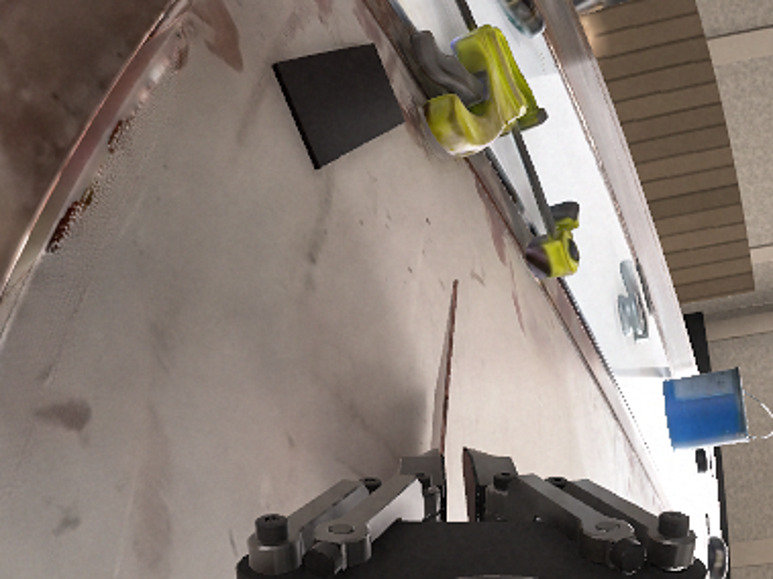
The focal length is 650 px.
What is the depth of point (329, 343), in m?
0.263
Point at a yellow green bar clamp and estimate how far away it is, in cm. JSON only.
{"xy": [482, 115], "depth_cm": 42.2}
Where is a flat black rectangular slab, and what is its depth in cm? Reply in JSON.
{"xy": [321, 98], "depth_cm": 27.6}
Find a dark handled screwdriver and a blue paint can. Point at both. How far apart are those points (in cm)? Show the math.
Dark handled screwdriver: pixel (521, 9), depth ≈ 60.0 cm
Blue paint can: pixel (710, 416), depth ≈ 123.0 cm
Gap in the image plane ≈ 64.4 cm
Depth gap = 123.0 − 60.0 = 63.0 cm
Distance = √(gap in the image plane² + depth gap²) = √(64.4² + 63.0²) = 90.1 cm
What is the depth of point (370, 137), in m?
0.314
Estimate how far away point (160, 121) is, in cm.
18.7
